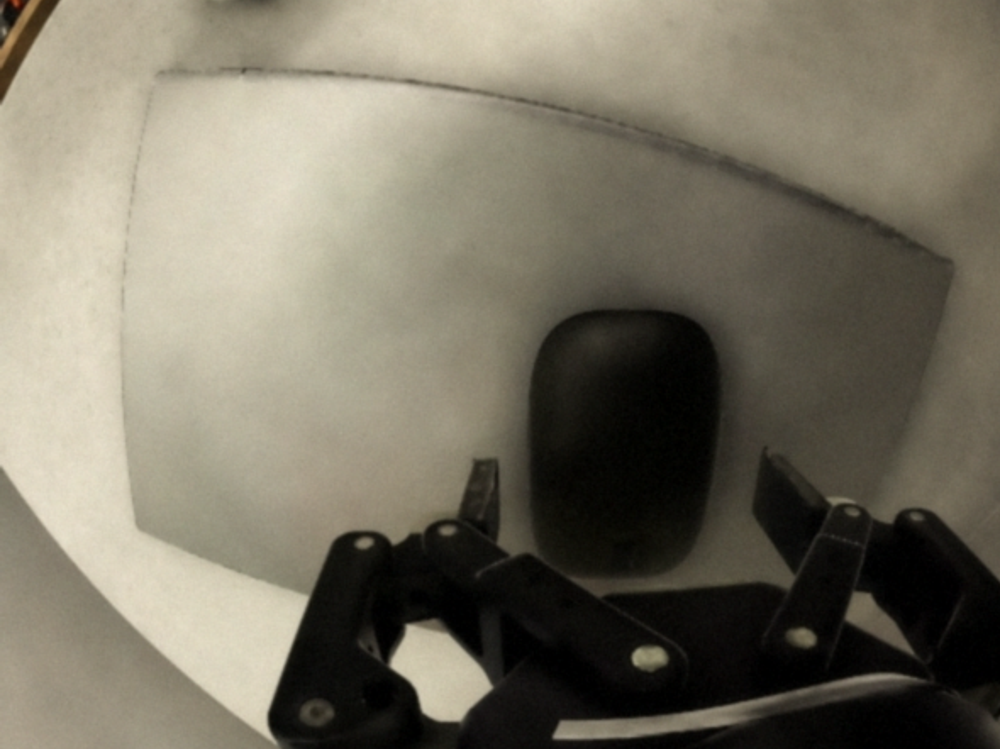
teleop check: sideways distance from claw to the point at (868,602)? Answer in a sentence. Answer: The left/right displacement of the point at (868,602) relative to the tool tip is 16.6 centimeters right.
What is the two-direction offset between the gripper axis and the point at (487,422)? Answer in a sentence. Answer: Aligning the claw with the point at (487,422) in the end effector's frame takes 4.9 centimeters left and 0.7 centimeters up.
In the gripper frame, what's the up/down move from the current aim to the point at (868,602)? Answer in a sentence. Answer: For the arm to point straight at the point at (868,602), its up/down shift in the gripper's own frame is 11.8 centimeters down.
What's the remaining forward stroke to the point at (487,422)? Answer in a sentence. Answer: Along where the gripper points, the separation between its tips and the point at (487,422) is 2.7 centimeters.
My camera shows the point at (288,21); should I move up or down in this frame to point straight at it? Answer in a sentence. Answer: To be aimed dead at the point at (288,21), I should move in my camera view up.
Is the point at (288,21) left or right of the robot hand? Answer in a sentence. Answer: The lateral correction needed for the point at (288,21) is to the left.
